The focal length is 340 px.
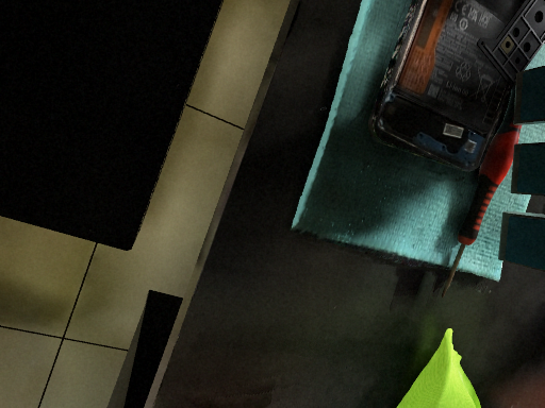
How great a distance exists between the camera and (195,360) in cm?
17.8

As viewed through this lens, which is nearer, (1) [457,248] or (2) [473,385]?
(1) [457,248]

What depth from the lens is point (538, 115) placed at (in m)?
0.151

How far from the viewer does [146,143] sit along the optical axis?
49.1 cm

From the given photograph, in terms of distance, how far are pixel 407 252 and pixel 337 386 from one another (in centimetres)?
9.2

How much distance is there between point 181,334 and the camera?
17.3 centimetres

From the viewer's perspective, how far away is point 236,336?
181 mm

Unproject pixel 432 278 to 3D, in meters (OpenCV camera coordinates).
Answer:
(0.098, 0.046, 0.207)

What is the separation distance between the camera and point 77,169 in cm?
47.5

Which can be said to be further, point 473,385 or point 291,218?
point 473,385

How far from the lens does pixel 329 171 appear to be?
172mm

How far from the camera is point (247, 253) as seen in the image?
0.570 ft

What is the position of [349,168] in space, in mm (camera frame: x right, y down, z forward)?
(40, -18, 174)

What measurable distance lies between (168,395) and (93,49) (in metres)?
0.453

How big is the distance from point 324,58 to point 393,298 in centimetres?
14.1

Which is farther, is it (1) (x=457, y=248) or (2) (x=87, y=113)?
(2) (x=87, y=113)

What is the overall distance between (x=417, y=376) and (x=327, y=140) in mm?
167
